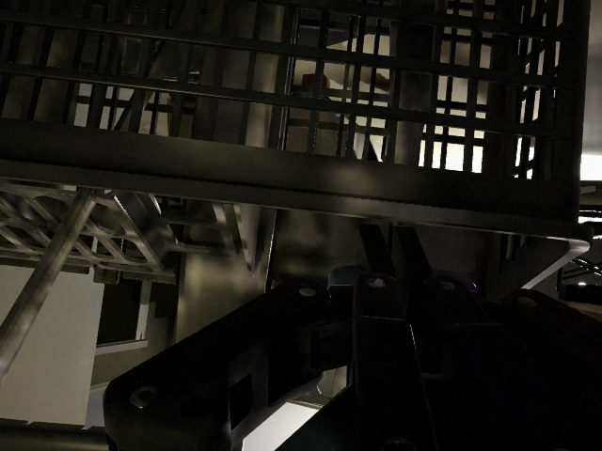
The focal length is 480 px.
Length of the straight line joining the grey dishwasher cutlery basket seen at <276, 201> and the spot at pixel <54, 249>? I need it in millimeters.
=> roughly 60 mm
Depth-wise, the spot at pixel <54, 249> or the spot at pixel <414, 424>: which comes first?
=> the spot at pixel <414, 424>
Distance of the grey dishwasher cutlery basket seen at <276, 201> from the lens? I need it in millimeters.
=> roughly 128 mm
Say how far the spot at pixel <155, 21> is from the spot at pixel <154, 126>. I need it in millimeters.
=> roughly 72 mm
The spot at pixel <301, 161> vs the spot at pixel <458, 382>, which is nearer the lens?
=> the spot at pixel <458, 382>
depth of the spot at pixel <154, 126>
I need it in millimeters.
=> roughly 203 mm
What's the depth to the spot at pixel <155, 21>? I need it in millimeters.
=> roughly 136 mm
